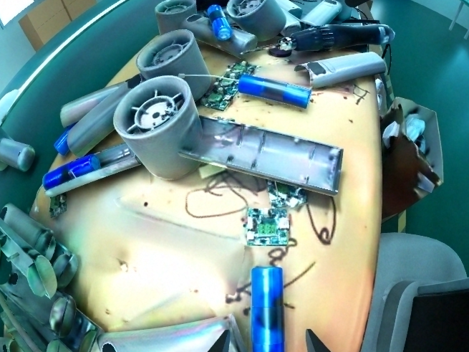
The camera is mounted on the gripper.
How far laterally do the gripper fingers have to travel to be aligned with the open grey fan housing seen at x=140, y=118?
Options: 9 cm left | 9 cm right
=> 9 cm left
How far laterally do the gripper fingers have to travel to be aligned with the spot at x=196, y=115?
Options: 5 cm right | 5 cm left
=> 5 cm left
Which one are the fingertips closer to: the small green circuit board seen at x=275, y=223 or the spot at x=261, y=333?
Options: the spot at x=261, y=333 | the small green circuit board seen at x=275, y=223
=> the spot at x=261, y=333
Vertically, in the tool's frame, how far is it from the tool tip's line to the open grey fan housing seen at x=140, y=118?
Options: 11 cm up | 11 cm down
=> 11 cm up
